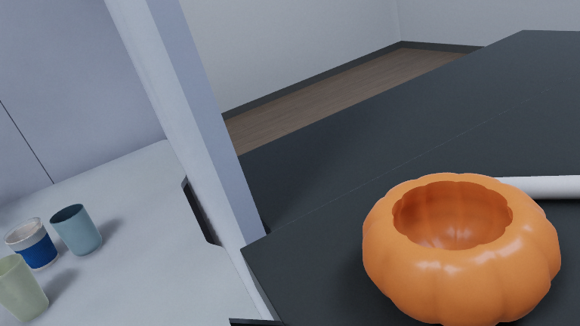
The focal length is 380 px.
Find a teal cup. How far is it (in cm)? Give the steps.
Pixel: (73, 227)
Endpoints: (63, 209), (92, 252)
Size in pixels = √((92 − 63)² + (252 − 209)²) = 52 px
Real size ≈ 11.9 cm
Distance = focal length × real size ÷ size in pixels = 380 × 11.9 ÷ 52 = 87.0 cm
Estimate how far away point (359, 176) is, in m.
0.307
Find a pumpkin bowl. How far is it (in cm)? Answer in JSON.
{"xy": [479, 262], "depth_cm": 14.8}
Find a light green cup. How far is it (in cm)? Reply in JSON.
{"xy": [18, 296], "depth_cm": 67.2}
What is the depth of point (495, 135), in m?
0.307
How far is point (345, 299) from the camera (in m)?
0.204
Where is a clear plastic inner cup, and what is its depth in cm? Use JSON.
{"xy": [23, 229], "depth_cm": 85.5}
